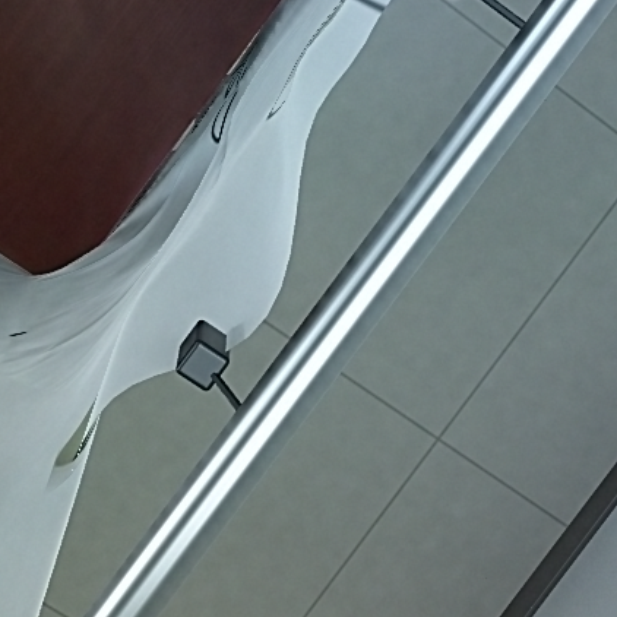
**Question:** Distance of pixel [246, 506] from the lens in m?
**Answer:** 2.38 m

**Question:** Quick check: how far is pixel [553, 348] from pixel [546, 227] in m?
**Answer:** 0.21 m

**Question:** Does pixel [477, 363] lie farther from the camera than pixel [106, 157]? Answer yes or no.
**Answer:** yes

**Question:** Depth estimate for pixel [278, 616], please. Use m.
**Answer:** 2.43 m

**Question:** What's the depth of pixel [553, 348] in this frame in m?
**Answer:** 2.33 m

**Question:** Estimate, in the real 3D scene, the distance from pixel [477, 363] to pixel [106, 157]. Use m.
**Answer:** 1.02 m

